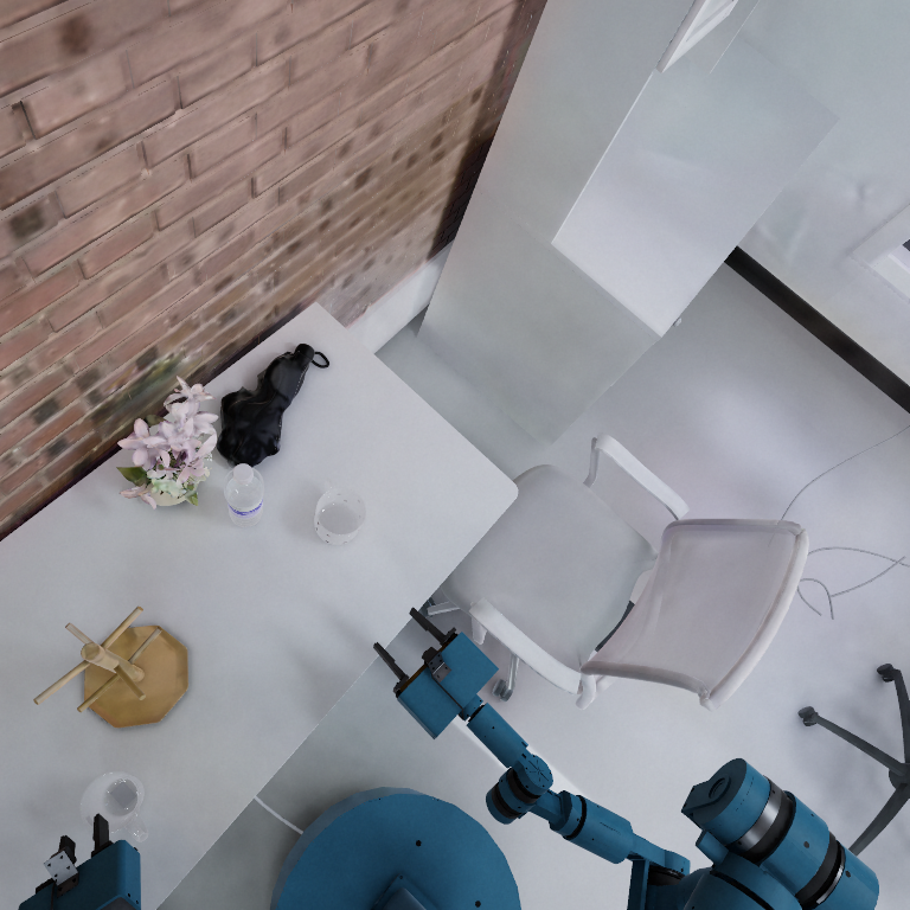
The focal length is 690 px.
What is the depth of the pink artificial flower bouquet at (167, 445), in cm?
114.1
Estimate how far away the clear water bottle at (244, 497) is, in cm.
111.9
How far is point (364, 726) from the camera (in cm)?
188.7
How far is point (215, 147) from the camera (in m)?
0.924
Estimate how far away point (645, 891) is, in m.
1.054
